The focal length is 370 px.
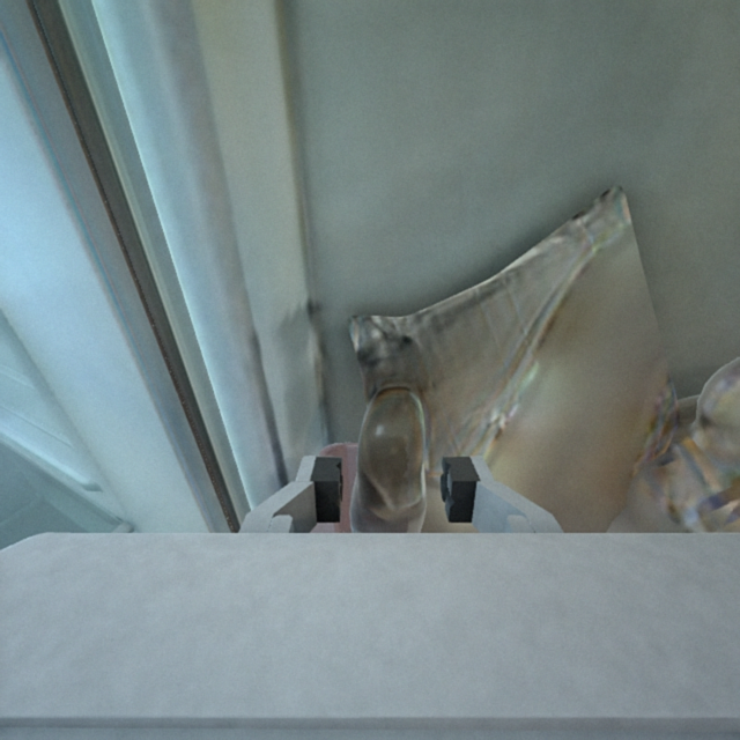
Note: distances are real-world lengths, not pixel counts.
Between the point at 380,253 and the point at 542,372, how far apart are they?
0.278 ft

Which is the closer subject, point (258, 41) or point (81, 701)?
point (81, 701)

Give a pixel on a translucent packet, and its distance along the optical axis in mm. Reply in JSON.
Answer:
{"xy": [380, 451], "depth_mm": 137}

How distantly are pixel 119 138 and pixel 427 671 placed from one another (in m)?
0.168

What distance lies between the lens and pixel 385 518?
15.3cm

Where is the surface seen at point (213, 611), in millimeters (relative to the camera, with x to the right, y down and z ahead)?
(-31, 47, 72)

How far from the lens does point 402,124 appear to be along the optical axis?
0.134m

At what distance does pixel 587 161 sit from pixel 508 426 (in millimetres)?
107

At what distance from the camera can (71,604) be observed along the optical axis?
7.3 cm

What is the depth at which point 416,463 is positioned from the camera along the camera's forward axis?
0.140 metres

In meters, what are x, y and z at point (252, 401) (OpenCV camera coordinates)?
(-0.039, 0.011, 0.123)

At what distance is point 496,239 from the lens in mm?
157

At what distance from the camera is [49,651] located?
65 millimetres

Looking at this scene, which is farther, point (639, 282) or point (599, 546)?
point (639, 282)

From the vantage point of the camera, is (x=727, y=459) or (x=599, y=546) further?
(x=727, y=459)

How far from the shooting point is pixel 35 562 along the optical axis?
0.267 feet

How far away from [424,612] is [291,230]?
12.9 cm

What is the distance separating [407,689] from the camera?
0.196 ft
